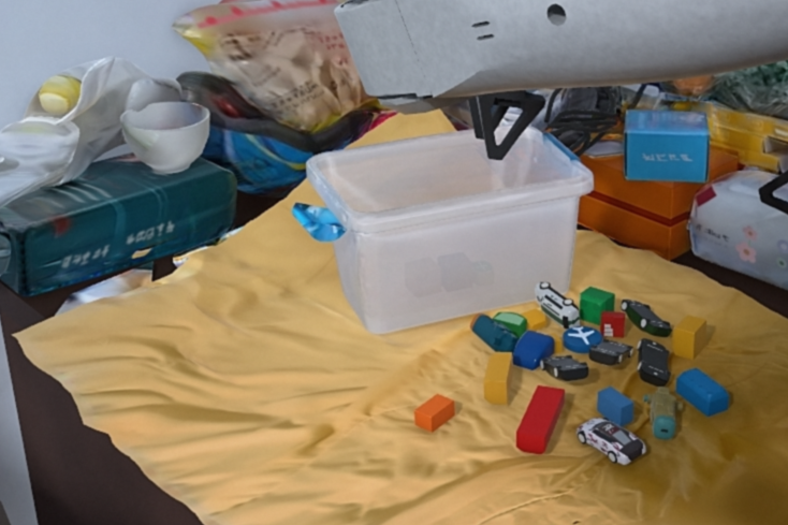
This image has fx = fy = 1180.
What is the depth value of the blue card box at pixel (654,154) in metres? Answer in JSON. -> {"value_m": 1.34}
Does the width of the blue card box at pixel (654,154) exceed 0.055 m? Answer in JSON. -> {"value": true}
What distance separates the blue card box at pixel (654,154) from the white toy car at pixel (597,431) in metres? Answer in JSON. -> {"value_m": 0.42}
